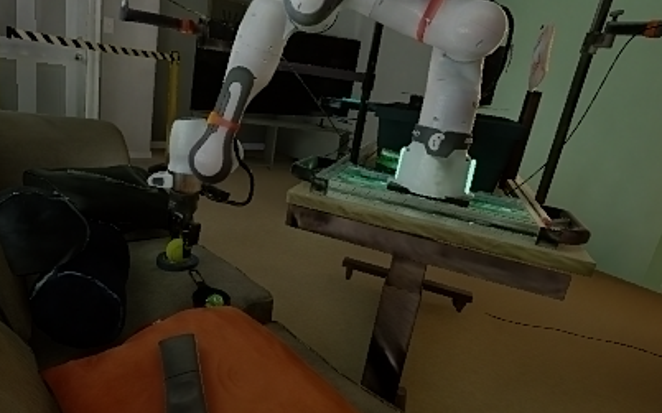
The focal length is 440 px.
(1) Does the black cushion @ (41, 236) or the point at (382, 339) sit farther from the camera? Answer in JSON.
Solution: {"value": "point at (382, 339)"}
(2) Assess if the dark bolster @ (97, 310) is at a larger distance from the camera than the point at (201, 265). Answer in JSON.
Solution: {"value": false}
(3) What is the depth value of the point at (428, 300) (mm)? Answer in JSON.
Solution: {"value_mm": 2224}
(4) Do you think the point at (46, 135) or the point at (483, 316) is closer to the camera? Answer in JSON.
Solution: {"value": "point at (46, 135)"}
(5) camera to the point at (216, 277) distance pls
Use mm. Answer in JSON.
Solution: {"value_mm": 1056}
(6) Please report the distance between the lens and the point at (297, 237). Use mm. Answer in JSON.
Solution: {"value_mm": 2716}
